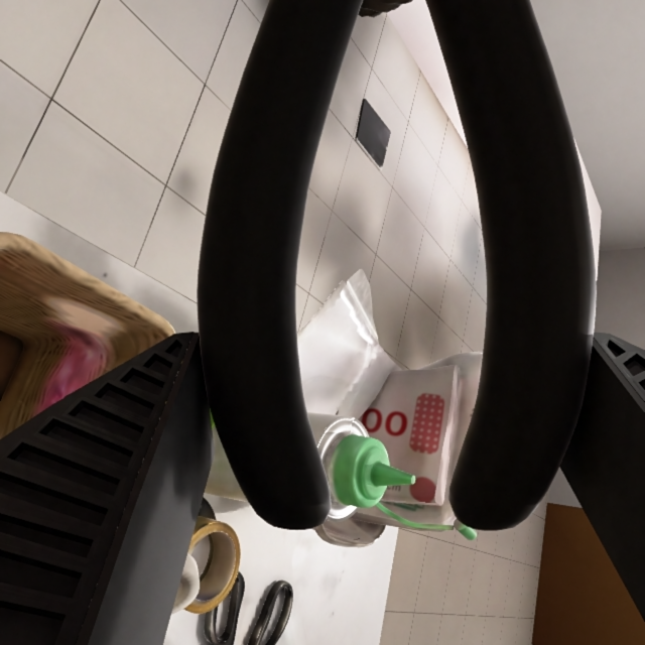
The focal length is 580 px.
(1) i need the depth for the black handled scissors at column 274, row 638
Round it.
Solution: 59 centimeters
(2) At what distance from the camera does the spot at column 270, row 263 appear? Round it.
Solution: 9 centimeters
(3) The spot at column 292, row 176: more than 20 centimeters from the lens or not? Write 1 for yes and 0 for no.
Solution: 0
(4) Checking: how far is the spot at column 317, row 115 from my camera right now? Round it.
Solution: 9 centimeters
